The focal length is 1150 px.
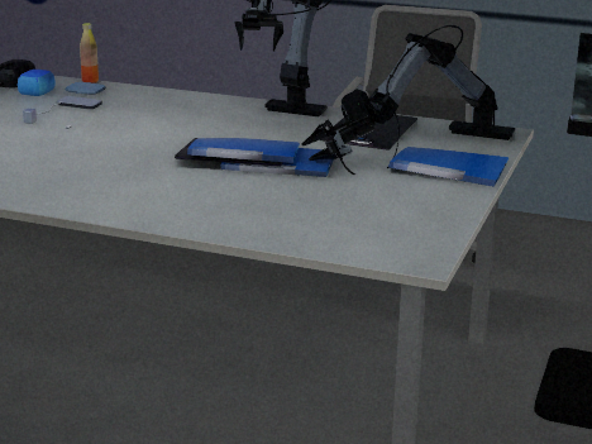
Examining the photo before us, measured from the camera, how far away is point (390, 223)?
2.954 meters

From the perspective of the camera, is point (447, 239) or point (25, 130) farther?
point (25, 130)

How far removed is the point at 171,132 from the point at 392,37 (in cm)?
122.9

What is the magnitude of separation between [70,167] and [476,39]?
1801 mm

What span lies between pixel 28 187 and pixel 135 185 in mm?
293

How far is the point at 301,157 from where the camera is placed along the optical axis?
335.9 centimetres

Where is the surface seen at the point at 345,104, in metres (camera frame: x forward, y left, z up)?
(3.230, -0.140, 0.330)

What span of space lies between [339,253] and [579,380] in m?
1.213

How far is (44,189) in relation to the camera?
313.4cm

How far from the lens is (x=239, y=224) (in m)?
2.931

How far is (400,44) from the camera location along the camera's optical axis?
14.598 feet

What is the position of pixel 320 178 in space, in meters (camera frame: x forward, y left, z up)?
(3.239, -0.069, 0.121)

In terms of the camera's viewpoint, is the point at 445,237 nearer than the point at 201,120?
Yes

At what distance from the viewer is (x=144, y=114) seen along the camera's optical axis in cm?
375.8

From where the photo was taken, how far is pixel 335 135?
3222 millimetres

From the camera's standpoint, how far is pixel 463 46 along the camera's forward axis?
4.397m
